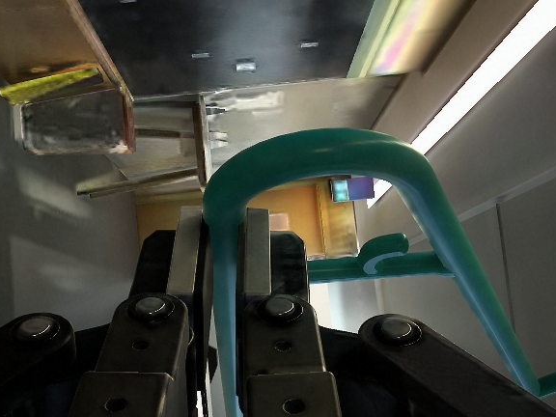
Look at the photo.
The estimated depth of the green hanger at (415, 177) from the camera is 0.163 m.
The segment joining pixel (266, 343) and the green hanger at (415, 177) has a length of 0.046 m.
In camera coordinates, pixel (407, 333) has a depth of 0.138 m.
